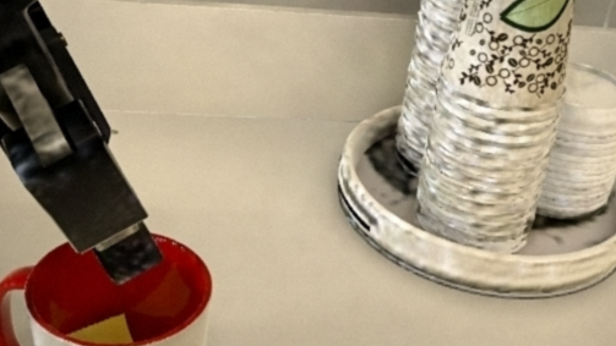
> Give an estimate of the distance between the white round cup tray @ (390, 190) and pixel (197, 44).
204 millimetres
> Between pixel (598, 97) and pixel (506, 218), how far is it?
129 millimetres
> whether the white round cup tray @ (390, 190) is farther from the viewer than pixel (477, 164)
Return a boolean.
true
